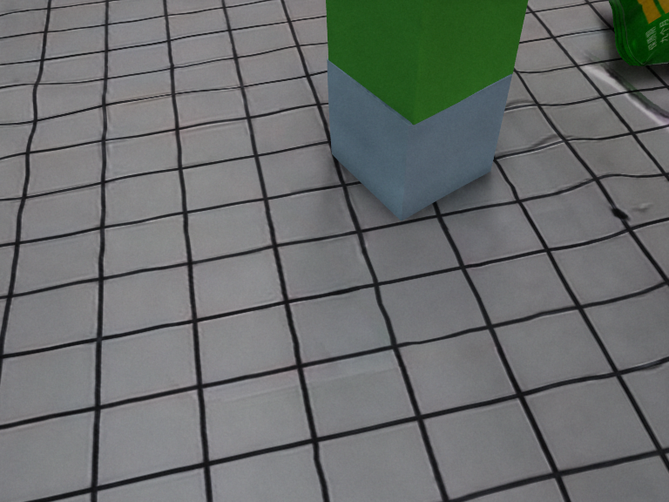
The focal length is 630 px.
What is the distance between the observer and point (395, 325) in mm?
312

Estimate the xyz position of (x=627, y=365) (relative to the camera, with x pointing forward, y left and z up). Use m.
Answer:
(0.293, -0.137, -0.054)

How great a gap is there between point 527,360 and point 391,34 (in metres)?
0.164

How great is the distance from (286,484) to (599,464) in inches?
5.19

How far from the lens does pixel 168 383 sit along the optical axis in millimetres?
296

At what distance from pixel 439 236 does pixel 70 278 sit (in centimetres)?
20.3

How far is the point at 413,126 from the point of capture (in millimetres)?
307

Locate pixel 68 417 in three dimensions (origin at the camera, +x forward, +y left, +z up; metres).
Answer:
(0.287, 0.122, -0.076)

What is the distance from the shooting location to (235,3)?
521 mm

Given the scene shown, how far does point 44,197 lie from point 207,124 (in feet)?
0.363

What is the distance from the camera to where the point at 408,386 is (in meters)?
0.291

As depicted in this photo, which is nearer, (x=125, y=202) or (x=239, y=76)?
(x=125, y=202)

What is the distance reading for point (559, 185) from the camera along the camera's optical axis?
1.218 feet

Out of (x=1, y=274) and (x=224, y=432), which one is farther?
(x=1, y=274)

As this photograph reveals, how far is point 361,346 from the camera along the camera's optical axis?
306 millimetres

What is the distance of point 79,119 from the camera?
1.397ft

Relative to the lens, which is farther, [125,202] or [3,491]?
[125,202]
